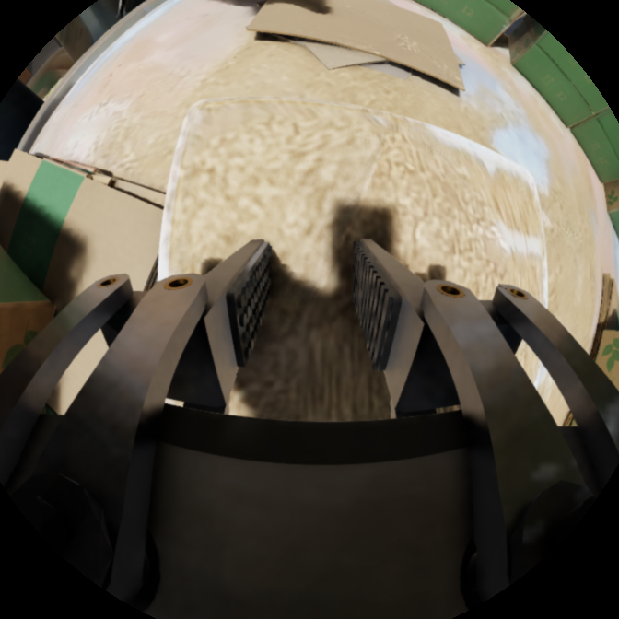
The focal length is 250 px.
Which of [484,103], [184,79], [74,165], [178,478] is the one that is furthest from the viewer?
[484,103]

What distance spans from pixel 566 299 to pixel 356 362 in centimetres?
35.6

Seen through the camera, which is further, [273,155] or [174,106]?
[174,106]

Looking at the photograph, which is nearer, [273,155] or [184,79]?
[273,155]

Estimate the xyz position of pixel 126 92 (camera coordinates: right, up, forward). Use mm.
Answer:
(-186, 216, 128)

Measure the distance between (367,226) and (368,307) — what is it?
4.3 cm

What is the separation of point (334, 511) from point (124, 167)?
23.6cm

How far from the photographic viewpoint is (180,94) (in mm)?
138

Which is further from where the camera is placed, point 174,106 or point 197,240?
point 174,106

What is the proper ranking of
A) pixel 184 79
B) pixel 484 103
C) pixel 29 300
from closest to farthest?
pixel 29 300 < pixel 184 79 < pixel 484 103

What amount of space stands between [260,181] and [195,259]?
0.137 ft

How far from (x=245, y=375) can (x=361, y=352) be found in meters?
0.049

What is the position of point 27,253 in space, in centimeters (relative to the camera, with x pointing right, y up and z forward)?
(-23.0, 3.9, 10.0)

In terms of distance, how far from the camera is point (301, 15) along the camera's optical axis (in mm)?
124

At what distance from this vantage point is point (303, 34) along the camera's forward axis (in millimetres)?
129

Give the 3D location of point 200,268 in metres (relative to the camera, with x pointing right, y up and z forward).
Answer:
(-0.044, 0.016, 0.091)

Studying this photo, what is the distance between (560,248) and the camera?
0.660 ft

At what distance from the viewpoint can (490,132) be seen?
0.176 m

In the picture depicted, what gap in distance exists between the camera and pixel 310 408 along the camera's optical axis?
10.0 cm

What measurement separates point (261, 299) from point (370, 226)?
0.056 metres

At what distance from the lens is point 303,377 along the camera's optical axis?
99 millimetres

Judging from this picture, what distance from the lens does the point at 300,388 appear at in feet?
0.324

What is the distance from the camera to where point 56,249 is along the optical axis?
0.348ft
